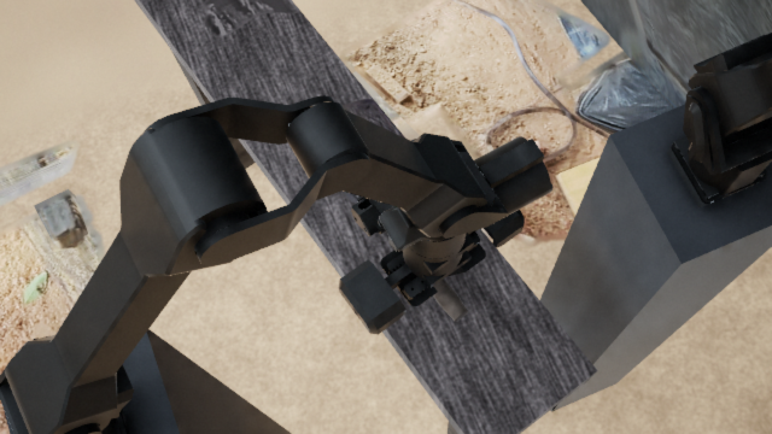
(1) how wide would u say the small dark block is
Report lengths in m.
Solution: 0.08 metres
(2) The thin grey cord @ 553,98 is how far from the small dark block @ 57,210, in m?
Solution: 1.09 metres
